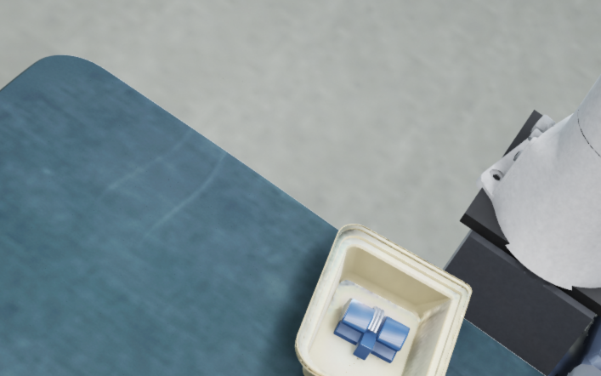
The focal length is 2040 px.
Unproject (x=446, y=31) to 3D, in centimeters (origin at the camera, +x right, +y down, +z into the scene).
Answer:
(24.5, -26.3, 342.5)

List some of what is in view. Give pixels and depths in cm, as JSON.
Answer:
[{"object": "beige food container", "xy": [385, 272], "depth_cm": 178.9}]

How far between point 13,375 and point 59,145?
265 millimetres

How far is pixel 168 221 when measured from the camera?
176.6 cm

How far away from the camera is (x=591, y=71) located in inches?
138.40

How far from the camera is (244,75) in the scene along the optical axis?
3134mm

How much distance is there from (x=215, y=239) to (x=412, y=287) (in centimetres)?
17.8

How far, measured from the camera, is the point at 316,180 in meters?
3.038

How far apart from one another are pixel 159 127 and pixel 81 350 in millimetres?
287

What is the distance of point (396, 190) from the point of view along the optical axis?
309.6 centimetres

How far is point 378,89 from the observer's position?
324.4cm

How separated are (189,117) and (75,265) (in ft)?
4.402

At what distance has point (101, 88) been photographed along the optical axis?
184.5 cm

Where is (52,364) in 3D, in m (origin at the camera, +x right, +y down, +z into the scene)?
(-0.196, 0.139, 1.606)

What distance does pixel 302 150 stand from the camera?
3.070 meters
